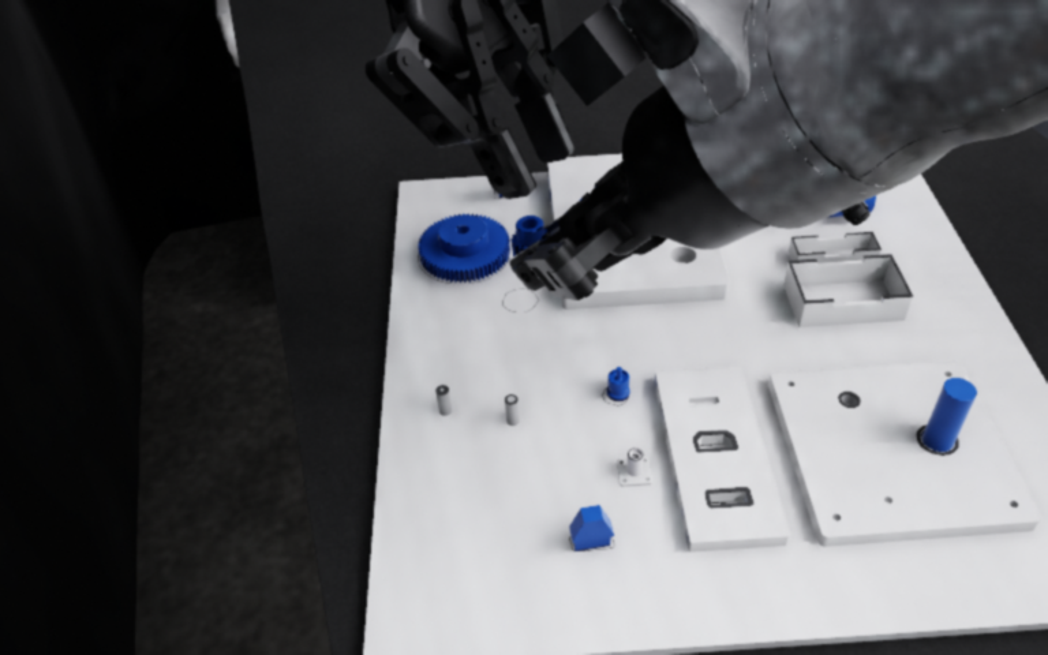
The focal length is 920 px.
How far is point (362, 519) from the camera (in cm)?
49.5
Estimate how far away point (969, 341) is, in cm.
55.8
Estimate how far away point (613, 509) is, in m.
0.484
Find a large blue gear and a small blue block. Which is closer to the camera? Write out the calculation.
Large blue gear: pixel (482, 246), depth ≈ 62.1 cm
Small blue block: pixel (592, 519), depth ≈ 44.9 cm
Comparison: 44.9 < 62.1
Answer: small blue block
